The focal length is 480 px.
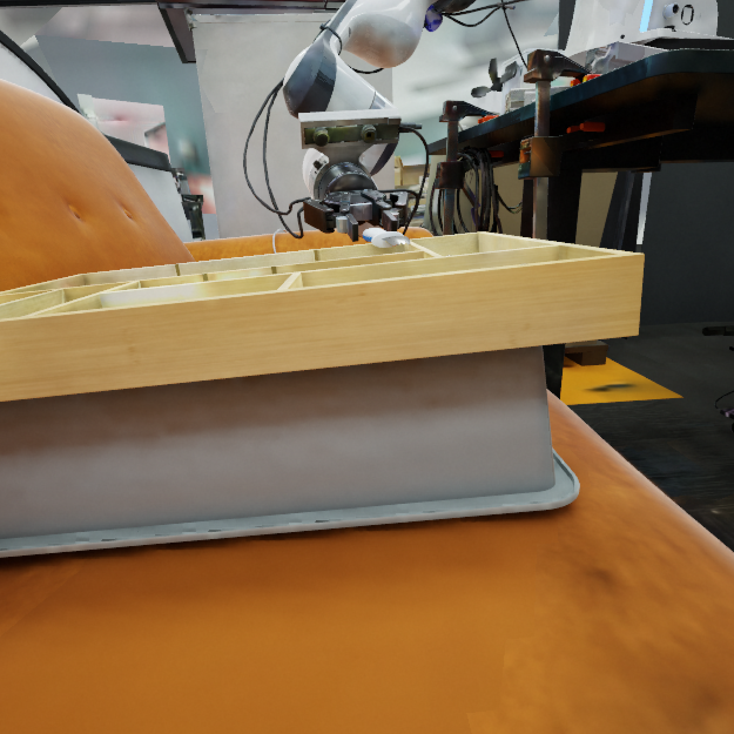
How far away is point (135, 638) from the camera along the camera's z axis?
0.759ft

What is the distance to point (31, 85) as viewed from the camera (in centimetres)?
101.7

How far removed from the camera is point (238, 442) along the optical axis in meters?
0.290

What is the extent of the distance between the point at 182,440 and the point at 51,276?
0.366 meters

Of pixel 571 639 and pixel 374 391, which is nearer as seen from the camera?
pixel 571 639

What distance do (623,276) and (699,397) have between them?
1660 mm

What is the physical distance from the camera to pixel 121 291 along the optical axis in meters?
0.317

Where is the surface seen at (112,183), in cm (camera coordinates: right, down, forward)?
(-43.4, -31.2, 81.9)

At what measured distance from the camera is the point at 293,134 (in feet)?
3.903

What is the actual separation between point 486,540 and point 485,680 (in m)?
0.088

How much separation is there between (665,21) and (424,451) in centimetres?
69.9

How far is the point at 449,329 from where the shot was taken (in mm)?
246

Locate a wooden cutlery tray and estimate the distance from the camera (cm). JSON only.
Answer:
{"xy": [76, 371], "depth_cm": 24.7}

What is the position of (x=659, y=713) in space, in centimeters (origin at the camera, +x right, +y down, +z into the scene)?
(10.9, 12.9, 18.0)

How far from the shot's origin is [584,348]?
6.202 ft

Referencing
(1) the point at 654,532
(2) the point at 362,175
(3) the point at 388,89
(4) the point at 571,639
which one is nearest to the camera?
(4) the point at 571,639

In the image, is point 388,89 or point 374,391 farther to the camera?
point 388,89

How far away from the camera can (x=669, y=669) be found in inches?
7.76
